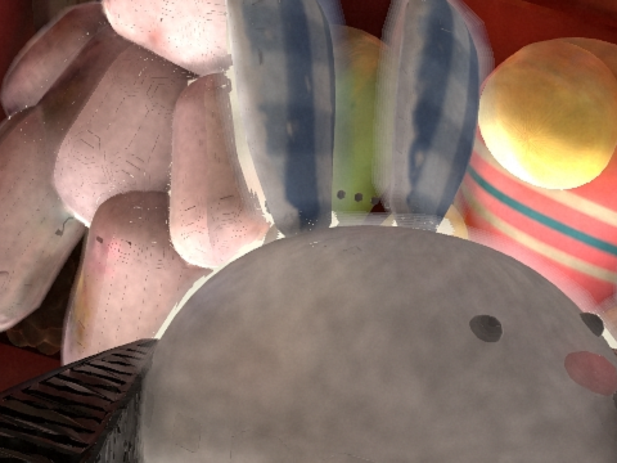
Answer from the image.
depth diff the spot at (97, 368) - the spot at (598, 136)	-2.5 inches
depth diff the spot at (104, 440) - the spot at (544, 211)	-4.8 inches
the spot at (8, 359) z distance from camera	13.1 inches
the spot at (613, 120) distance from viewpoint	8.3 inches
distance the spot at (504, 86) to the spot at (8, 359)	8.8 inches
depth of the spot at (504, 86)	8.4 inches
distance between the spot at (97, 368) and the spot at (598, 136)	5.1 inches
